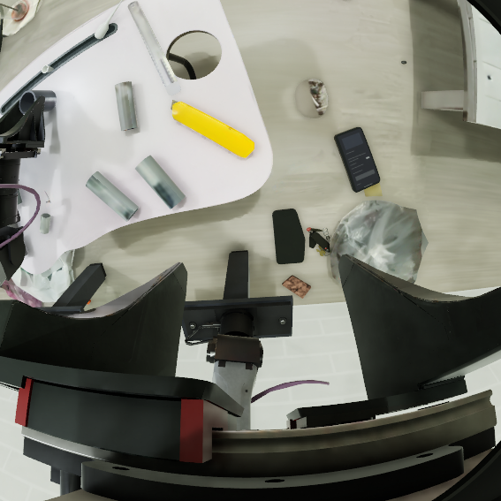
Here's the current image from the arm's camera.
Edge to edge, the flat black block spans 81 millimetres.
The direct distance between the flat black block near column 284, row 241 and the long thin grey strip near column 171, row 79 works out to 501 millimetres.
Between the pipe near column 124, row 102 and the yellow utility knife near column 201, row 121, the distance is 123 millimetres.
From the lens, the black smartphone is about 615 millimetres away.
